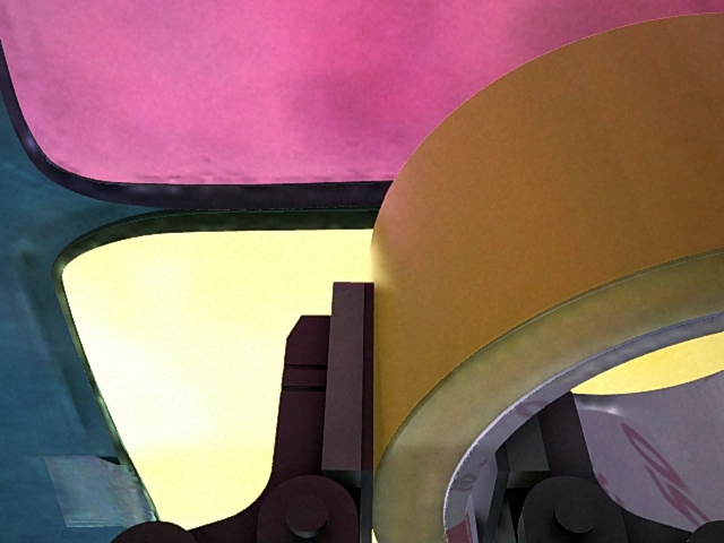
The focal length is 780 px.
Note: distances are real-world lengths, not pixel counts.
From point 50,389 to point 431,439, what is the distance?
0.735 ft

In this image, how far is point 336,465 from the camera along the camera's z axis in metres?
0.100

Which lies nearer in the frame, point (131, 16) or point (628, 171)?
point (628, 171)

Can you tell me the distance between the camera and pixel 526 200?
0.095 meters

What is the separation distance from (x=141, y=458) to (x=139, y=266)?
4.02 inches

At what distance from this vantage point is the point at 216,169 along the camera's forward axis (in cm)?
21.6

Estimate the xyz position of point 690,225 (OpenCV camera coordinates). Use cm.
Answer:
(3.4, -0.5, 7.9)

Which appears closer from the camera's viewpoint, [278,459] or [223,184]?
[278,459]

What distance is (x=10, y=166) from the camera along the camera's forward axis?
220 mm

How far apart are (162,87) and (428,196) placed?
0.111 metres

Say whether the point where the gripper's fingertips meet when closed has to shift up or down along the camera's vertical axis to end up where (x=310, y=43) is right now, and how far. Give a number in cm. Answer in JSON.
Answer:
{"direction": "up", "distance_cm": 6.9}

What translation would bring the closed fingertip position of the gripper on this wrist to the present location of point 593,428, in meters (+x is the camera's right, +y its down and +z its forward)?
(0.039, 0.020, 0.035)

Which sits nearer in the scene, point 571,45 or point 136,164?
point 571,45

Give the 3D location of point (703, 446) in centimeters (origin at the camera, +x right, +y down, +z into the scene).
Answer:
(6.8, 3.5, 15.6)

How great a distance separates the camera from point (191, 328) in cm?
25.8

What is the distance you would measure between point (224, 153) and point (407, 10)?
0.063 metres

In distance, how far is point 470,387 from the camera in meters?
0.090

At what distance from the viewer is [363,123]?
0.206 meters

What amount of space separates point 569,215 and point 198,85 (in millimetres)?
134

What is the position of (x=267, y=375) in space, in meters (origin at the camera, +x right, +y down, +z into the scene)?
(-0.033, 0.036, 0.273)

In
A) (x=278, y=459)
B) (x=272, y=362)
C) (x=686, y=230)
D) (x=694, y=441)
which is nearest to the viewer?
(x=686, y=230)

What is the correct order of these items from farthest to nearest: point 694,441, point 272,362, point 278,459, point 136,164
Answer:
point 272,362, point 136,164, point 694,441, point 278,459

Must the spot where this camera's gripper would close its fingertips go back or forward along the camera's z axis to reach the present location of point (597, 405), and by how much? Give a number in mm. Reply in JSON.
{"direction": "forward", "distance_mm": 39}

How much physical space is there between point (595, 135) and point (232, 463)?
0.803ft

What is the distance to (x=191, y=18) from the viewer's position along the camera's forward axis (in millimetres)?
187

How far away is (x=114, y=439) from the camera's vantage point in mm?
297

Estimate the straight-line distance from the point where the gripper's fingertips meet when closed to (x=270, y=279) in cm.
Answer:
12.1
